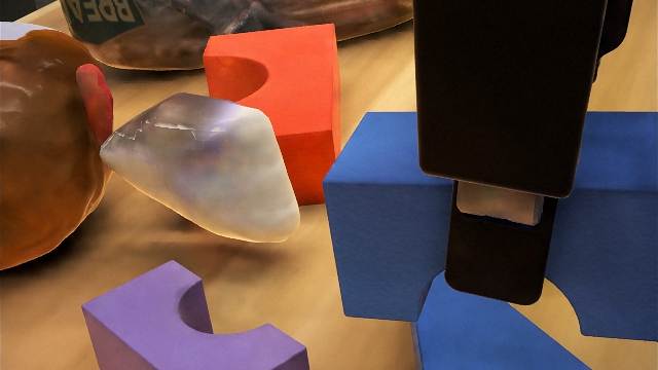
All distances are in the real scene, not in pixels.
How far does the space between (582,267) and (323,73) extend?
0.289m

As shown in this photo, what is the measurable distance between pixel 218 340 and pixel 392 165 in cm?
10.0

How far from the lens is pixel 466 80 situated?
143 millimetres

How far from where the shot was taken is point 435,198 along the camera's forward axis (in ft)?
0.663

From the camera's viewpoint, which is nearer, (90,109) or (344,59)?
(90,109)

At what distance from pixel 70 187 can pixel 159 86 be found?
210 mm

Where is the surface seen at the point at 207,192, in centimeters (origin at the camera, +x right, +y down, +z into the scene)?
(-4.6, 0.3, 35.1)

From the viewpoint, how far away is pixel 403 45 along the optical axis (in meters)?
0.604

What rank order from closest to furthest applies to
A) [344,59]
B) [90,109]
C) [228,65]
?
1. [90,109]
2. [228,65]
3. [344,59]

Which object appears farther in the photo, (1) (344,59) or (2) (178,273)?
(1) (344,59)

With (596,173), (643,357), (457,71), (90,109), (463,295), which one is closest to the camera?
(457,71)

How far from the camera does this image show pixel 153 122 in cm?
35.5

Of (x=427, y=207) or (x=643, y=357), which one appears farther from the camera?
(x=643, y=357)

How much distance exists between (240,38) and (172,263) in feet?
0.786

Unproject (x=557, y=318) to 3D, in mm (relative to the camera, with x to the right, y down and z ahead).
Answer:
(82, 48, 333)

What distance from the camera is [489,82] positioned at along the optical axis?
14.2cm

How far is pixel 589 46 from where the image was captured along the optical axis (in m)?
0.130

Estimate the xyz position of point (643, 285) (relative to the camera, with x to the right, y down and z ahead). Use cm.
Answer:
(6.7, 2.1, 19.6)

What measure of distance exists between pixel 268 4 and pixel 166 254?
22.7 cm

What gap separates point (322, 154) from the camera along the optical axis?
41.5cm

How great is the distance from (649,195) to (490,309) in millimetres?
102

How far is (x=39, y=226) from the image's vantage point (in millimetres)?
380

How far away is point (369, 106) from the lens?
1.712 ft
